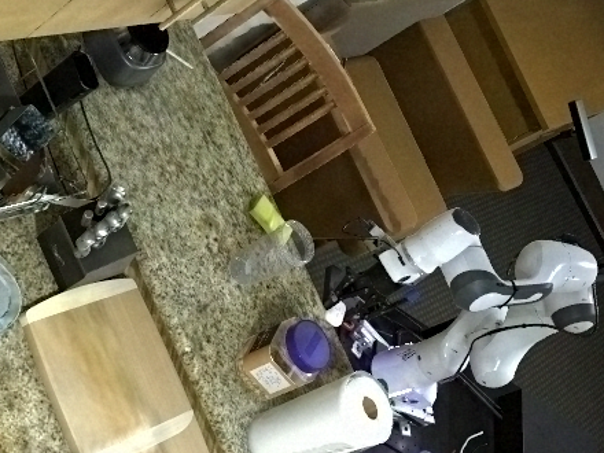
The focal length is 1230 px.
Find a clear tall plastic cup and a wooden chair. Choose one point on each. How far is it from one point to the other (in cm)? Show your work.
Clear tall plastic cup: at (265, 260), depth ≈ 266.0 cm
Wooden chair: at (315, 55), depth ≈ 324.2 cm
Offset in the image plane ≈ 54.9 cm
Depth offset = 324.2 − 266.0 = 58.2 cm
Total distance = √(offset in the image plane² + depth offset²) = √(54.9² + 58.2²) = 80.0 cm
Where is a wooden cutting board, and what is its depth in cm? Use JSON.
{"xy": [105, 422], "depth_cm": 245.0}
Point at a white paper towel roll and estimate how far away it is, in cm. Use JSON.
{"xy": [324, 439], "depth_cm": 245.0}
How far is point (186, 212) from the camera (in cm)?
272.1
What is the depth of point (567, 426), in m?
3.751
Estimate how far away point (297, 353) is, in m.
2.531
